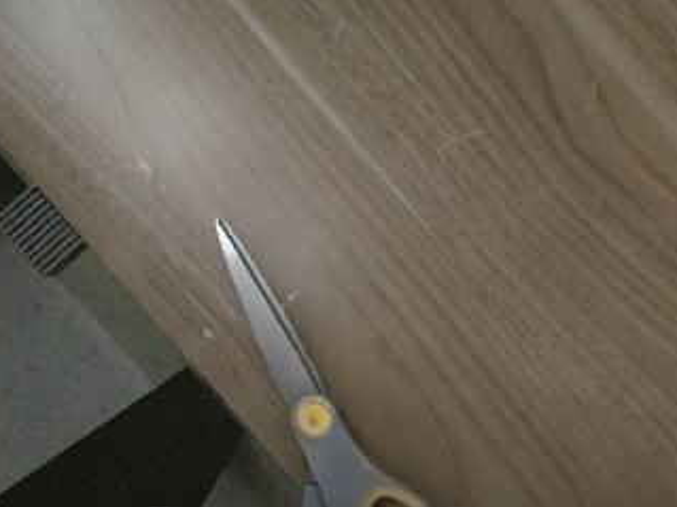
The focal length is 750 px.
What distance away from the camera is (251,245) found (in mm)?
323

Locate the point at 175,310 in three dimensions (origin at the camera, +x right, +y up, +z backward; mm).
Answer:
(-70, -25, -324)

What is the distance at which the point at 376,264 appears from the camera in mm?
322

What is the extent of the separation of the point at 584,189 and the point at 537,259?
0.036 m

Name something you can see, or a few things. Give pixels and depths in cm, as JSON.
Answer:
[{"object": "scissors", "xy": [346, 491], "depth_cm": 31.1}]

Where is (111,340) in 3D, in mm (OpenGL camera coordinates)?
(-360, -139, -1195)

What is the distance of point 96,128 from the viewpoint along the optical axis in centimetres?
32.4

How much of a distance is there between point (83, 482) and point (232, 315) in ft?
1.385

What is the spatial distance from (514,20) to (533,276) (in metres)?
0.110

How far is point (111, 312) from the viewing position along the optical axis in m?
1.195

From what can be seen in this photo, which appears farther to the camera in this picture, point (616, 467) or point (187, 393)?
point (187, 393)

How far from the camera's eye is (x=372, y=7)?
1.059ft

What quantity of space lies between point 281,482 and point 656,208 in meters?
0.979

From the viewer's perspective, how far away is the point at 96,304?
1196 mm

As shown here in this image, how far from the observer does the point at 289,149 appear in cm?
32.3

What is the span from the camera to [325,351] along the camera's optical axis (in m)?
0.323

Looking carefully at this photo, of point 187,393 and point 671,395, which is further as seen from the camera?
point 187,393

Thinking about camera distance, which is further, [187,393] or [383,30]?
[187,393]
